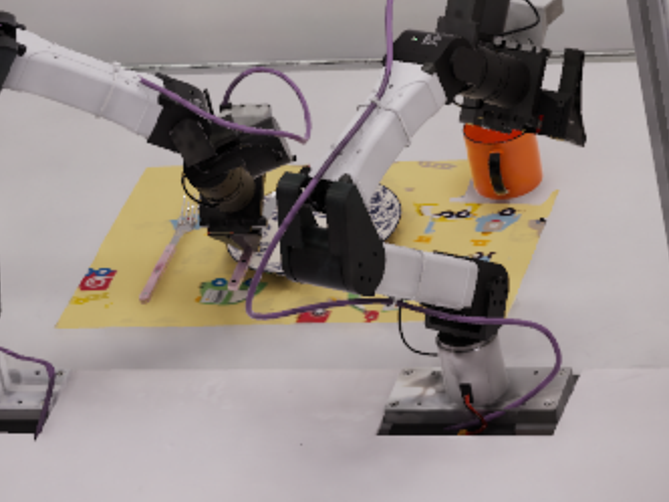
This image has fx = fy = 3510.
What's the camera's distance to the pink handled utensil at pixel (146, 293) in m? Roughly 4.23 m
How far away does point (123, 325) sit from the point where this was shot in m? Roughly 4.19 m
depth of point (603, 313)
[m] Roughly 4.01 m
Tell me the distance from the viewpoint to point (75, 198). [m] Roughly 4.48 m
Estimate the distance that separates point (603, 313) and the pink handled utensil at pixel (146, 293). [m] Roughly 0.58 m
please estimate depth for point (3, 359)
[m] Roughly 4.09 m
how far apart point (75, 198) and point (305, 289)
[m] Roughly 0.43 m
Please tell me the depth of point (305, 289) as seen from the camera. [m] Roughly 4.18 m
